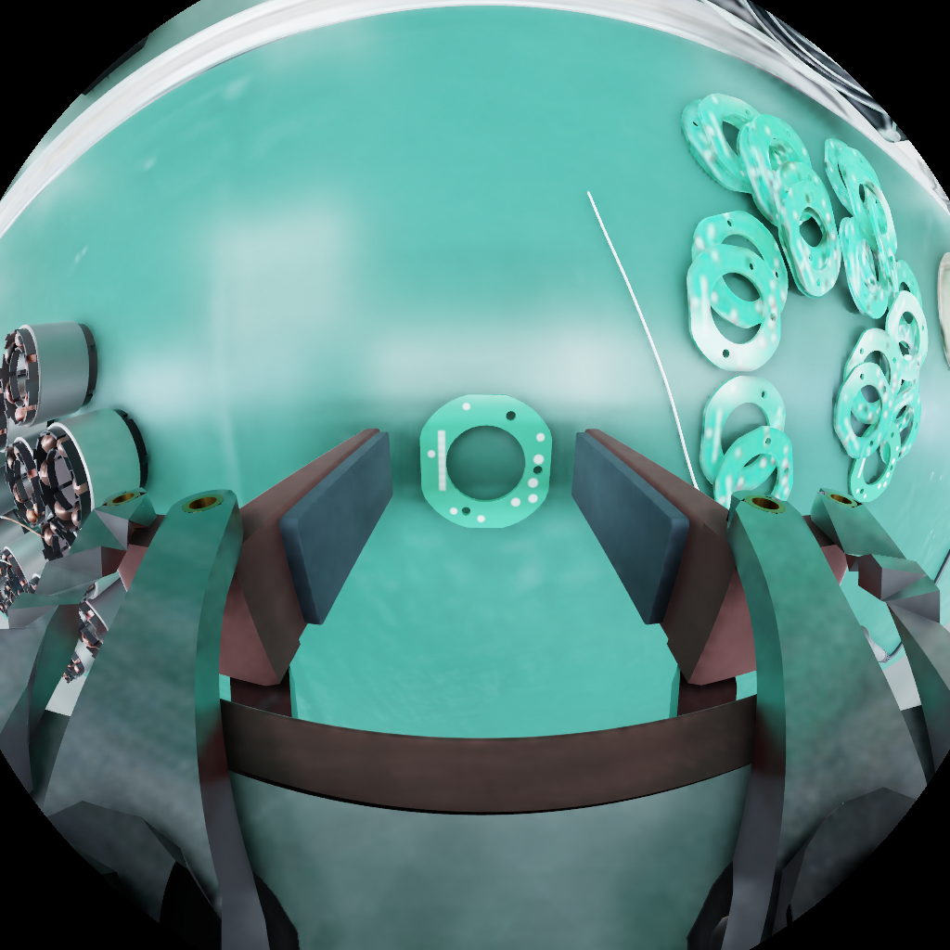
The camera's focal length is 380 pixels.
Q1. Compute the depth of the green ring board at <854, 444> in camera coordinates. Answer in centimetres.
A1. ~11 centimetres.

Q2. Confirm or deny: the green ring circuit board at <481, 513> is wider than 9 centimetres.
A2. No.

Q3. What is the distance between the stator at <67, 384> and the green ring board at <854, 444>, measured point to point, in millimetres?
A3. ~340 millimetres.

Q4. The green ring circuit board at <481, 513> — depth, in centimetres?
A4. ~12 centimetres.

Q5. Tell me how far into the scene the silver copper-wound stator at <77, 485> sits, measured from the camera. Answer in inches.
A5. ~3 inches.

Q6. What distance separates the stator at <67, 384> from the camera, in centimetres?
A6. ~9 centimetres.

